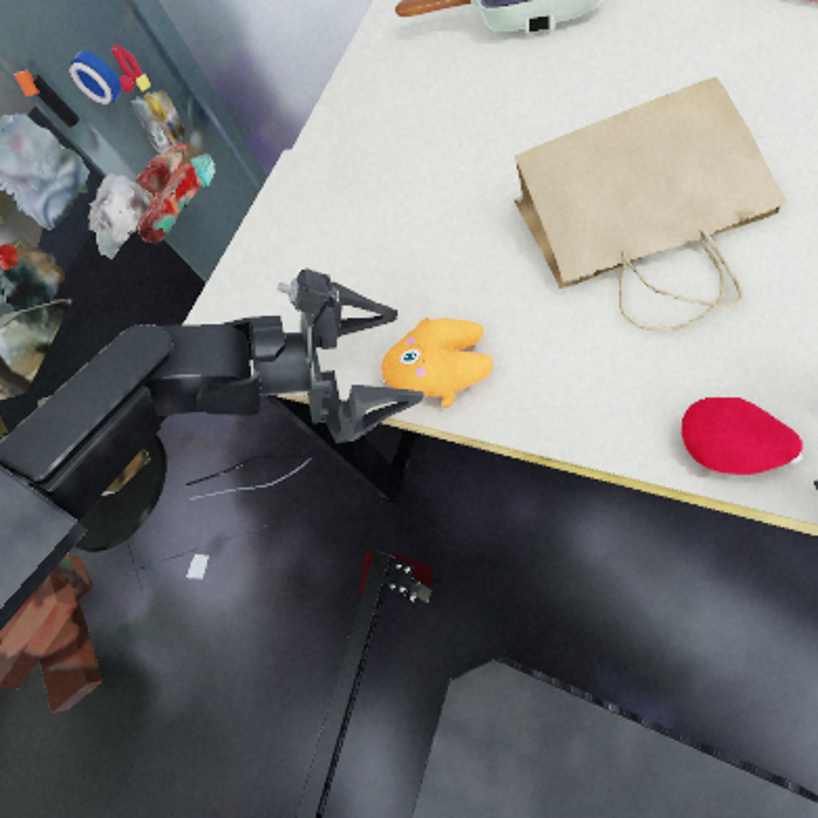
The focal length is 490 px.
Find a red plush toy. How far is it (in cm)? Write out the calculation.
Position in the image: (708, 440)
Opposite edges: (741, 397), (741, 474)
Size in the image = 474 − 397 = 77 px
Real size ≈ 6.0 cm
Depth = focal length × real size / size in the image = 490 × 6.0 / 77 = 38.2 cm
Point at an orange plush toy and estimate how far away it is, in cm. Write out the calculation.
Position in the image: (432, 346)
Opposite edges: (411, 330), (464, 388)
Size in the image = √((464 − 411)² + (388 − 330)²) = 79 px
Real size ≈ 8.1 cm
Depth = focal length × real size / size in the image = 490 × 8.1 / 79 = 50.2 cm
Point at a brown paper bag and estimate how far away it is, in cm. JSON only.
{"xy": [643, 153], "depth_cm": 49.0}
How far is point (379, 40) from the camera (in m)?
0.857
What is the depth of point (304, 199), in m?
0.735
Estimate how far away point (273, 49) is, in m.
1.118
